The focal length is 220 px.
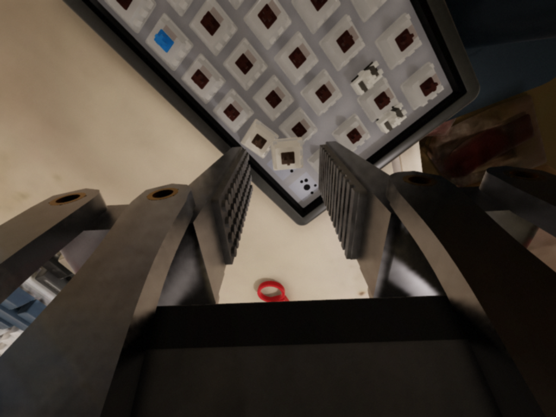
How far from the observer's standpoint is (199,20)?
91mm

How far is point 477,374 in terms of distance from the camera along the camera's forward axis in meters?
0.019

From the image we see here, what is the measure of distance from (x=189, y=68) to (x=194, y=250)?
97 mm

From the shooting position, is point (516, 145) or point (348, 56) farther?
point (516, 145)

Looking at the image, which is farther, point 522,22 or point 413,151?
point 522,22

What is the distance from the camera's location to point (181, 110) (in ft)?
0.352

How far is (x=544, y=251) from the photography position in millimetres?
328

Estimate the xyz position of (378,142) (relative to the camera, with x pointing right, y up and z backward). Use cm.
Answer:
(5.6, 3.6, -12.2)

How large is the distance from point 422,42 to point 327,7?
0.048 metres

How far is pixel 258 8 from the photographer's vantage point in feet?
0.294

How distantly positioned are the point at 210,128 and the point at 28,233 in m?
0.089

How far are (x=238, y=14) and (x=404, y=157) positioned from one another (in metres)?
0.118

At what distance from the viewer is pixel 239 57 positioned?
9.7 centimetres

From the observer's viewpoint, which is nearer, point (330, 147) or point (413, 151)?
point (330, 147)

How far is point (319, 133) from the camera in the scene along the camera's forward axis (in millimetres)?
119

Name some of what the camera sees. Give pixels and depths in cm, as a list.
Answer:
- white switch [292, 158]: 10.1 cm
- dark red packet [487, 143]: 91.2 cm
- red switch puller [273, 299]: 21.2 cm

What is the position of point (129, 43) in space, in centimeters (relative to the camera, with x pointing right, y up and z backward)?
(-6.4, 7.1, -9.5)

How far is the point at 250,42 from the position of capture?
0.327 feet
